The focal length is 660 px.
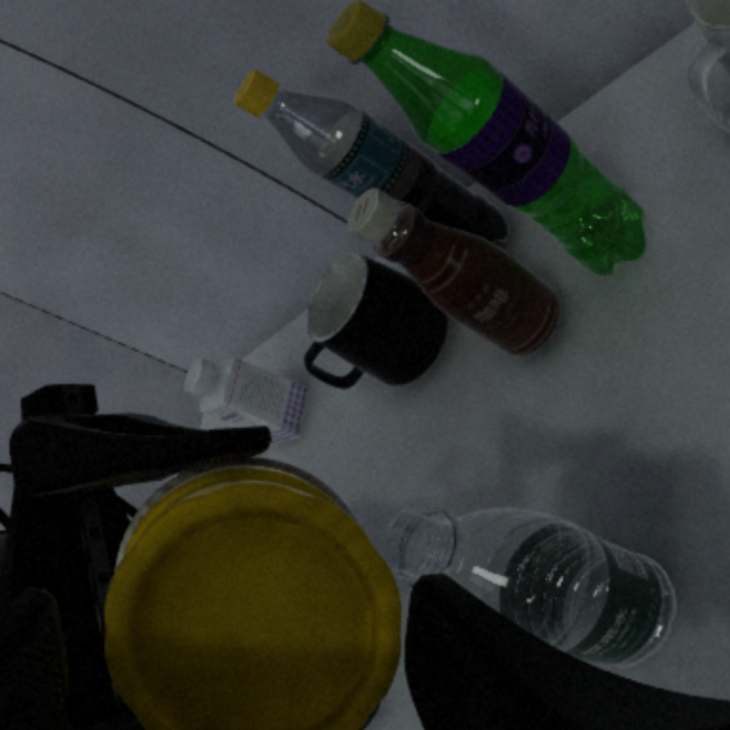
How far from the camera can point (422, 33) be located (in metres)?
0.477

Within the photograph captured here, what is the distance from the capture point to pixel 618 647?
0.885 feet

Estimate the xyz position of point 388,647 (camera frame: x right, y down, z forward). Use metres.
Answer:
(0.005, 0.046, 0.100)

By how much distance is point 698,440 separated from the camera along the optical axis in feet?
1.087

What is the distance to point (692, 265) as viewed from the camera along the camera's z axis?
376 millimetres

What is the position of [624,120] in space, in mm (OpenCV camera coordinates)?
(209, -190, 468)

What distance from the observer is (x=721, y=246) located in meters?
0.362

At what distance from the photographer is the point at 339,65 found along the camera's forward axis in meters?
0.507

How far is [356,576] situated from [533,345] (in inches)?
14.32

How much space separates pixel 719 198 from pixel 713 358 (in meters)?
0.109

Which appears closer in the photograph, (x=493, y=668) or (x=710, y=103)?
(x=493, y=668)

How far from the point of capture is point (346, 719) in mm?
96

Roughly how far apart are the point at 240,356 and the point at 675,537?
0.684m

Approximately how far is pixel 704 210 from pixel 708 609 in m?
0.242

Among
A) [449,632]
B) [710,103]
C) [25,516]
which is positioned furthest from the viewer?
[710,103]

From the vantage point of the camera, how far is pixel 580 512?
37.6 cm

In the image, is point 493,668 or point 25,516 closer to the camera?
point 493,668
